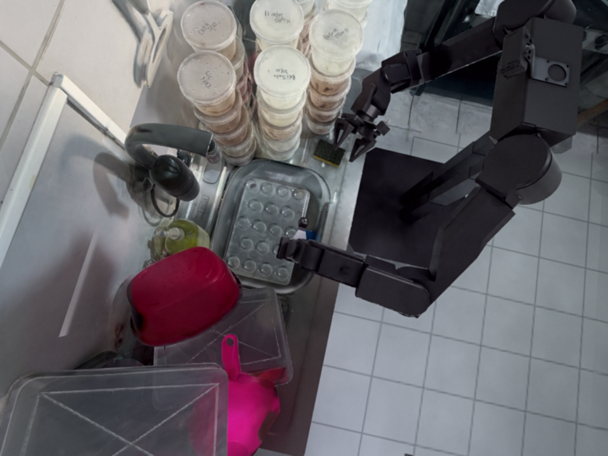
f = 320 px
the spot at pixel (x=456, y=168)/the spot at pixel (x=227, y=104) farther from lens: the spot at pixel (x=456, y=168)
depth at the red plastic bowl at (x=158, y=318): 25 in
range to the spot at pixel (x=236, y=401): 24 in
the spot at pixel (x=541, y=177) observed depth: 24 in
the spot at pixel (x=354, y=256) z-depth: 31 in
